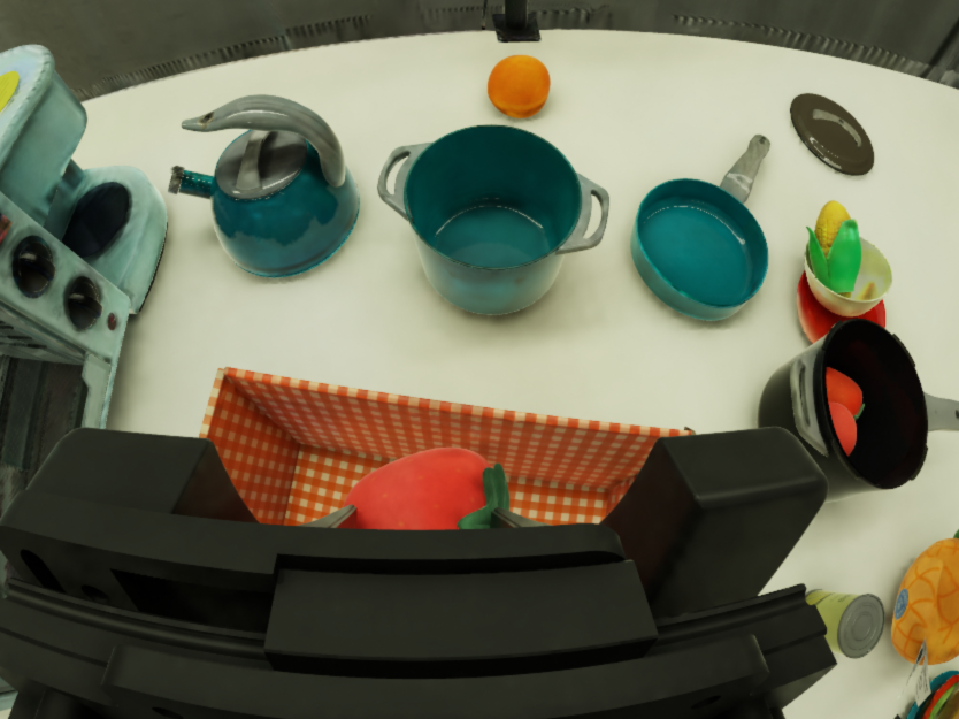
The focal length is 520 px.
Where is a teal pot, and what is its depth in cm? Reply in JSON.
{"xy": [515, 226], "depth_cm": 40.1}
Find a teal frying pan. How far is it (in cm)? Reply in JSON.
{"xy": [676, 255], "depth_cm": 37.7}
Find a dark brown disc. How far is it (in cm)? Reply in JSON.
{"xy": [842, 140], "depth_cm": 39.6}
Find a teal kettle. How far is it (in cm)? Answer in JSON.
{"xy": [325, 206], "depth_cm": 37.6}
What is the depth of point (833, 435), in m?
0.230
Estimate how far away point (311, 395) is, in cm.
26.9
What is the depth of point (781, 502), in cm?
4.3
